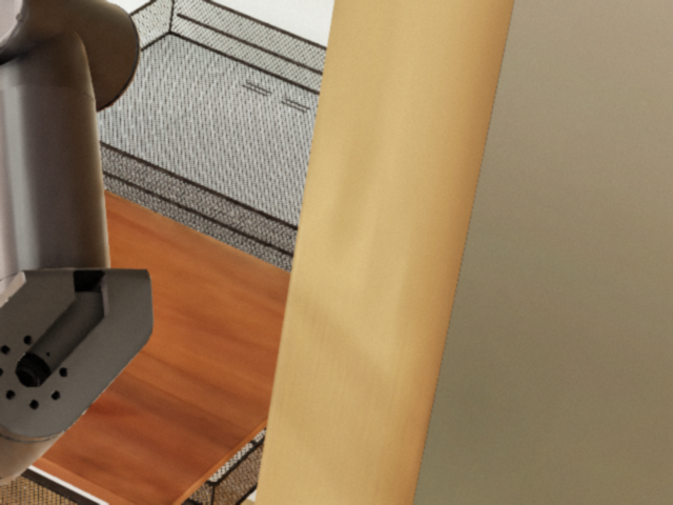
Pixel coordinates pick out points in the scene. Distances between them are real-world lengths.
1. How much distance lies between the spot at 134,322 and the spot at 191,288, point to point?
They're about 0.43 m apart.
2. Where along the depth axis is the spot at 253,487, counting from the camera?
Roughly 2.06 m.
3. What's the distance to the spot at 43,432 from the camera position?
1.53 m or so.
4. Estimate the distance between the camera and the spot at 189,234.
The spot at 189,234 sits about 2.06 m away.
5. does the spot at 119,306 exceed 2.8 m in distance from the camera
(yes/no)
No.
